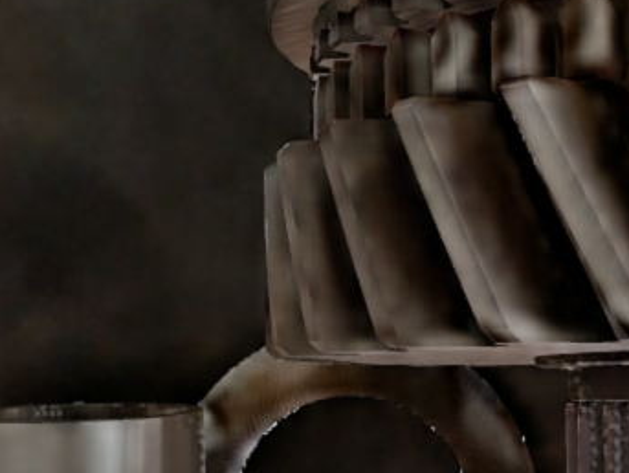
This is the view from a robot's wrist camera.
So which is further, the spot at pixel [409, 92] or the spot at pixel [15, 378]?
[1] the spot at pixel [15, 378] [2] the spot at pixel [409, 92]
1
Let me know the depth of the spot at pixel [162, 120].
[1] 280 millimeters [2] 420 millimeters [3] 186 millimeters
3
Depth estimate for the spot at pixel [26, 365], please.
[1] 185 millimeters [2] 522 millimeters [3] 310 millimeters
1
